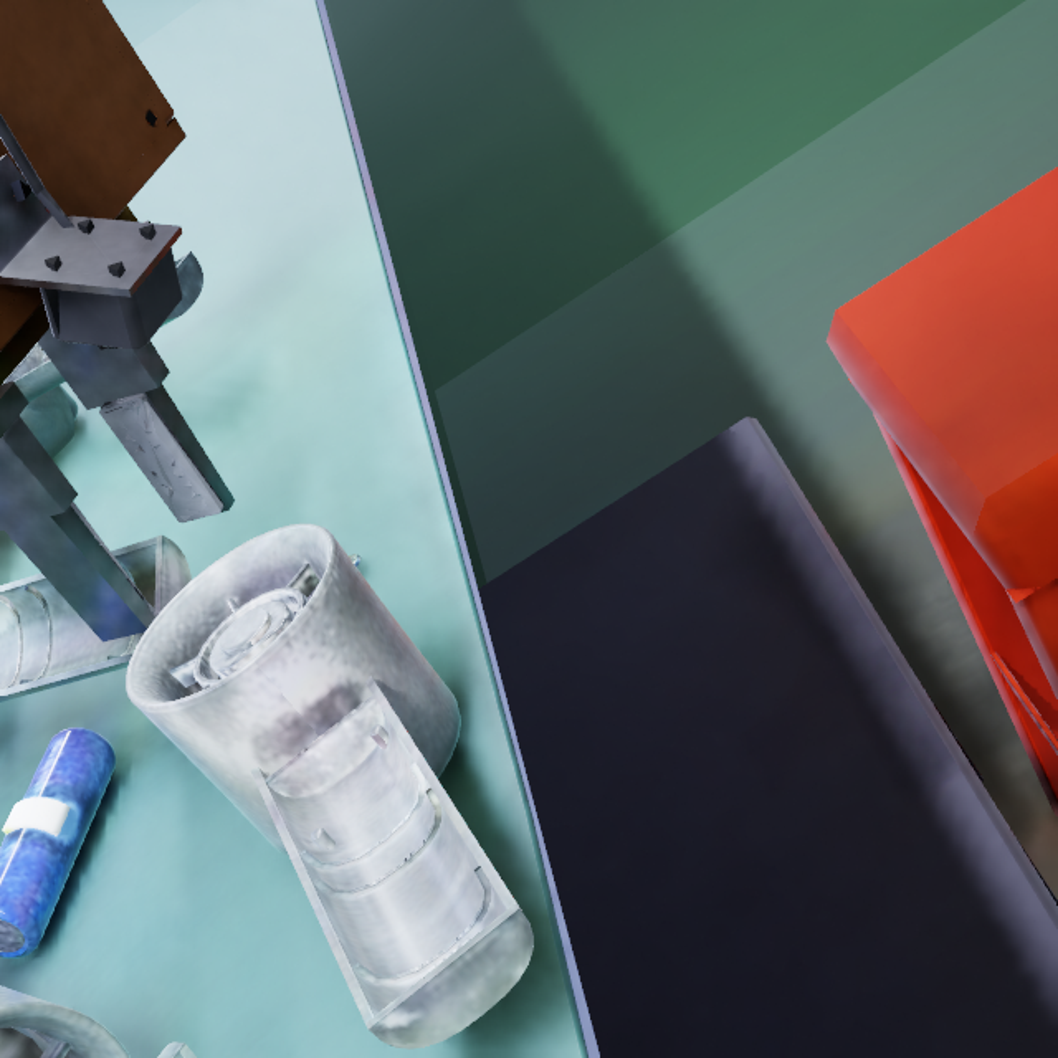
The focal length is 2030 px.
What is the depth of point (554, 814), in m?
1.154
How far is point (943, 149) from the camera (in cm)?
229.3
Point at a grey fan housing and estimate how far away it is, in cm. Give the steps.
Pixel: (318, 642)
Opposite edges: (271, 844), (458, 709)
Span in pixels = √((458 - 271)² + (844 - 709)²) = 231 px
Actual span ≈ 4.9 cm
Distance from the camera = focal length × actual span / span in pixels = 2030 × 4.9 / 231 = 43.1 cm
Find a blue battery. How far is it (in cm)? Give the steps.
Pixel: (57, 779)
Opposite edges: (5, 826), (76, 856)
Span in pixels = √((76 - 5)² + (856 - 826)²) = 77 px
Actual span ≈ 1.8 cm
Distance from the camera = focal length × actual span / span in pixels = 2030 × 1.8 / 77 = 47.5 cm
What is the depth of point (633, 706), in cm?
119.0
